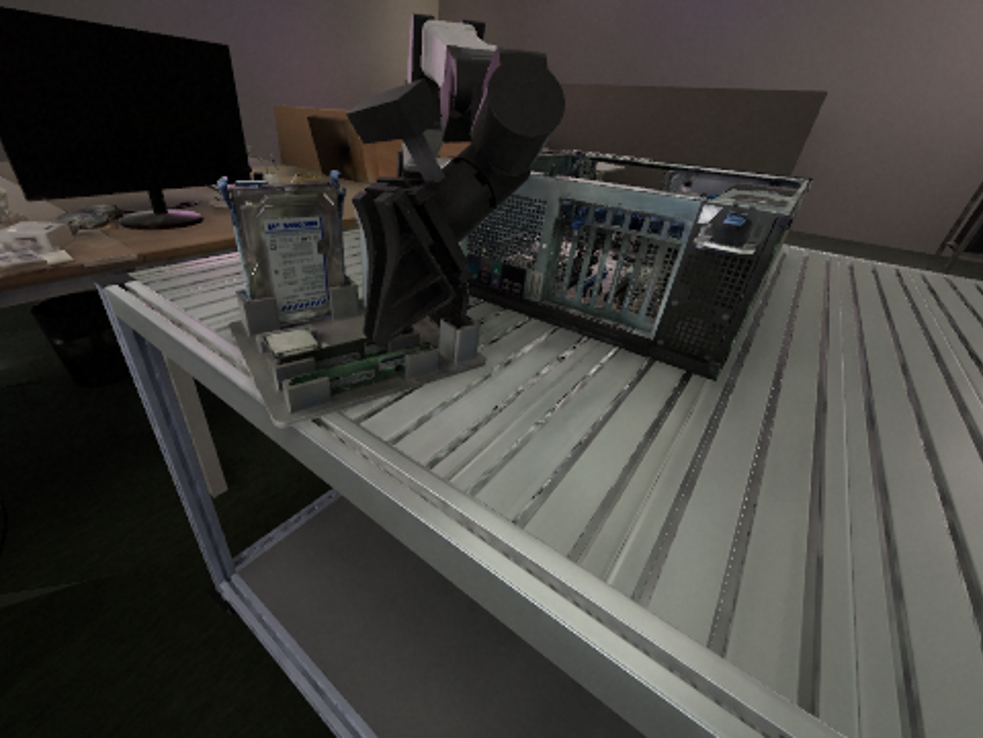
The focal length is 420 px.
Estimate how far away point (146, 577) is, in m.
1.08
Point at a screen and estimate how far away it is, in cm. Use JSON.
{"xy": [107, 121], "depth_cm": 95.1}
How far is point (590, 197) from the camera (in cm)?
47.4
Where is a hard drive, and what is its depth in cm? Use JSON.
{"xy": [285, 244], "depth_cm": 44.3}
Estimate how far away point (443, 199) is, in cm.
34.2
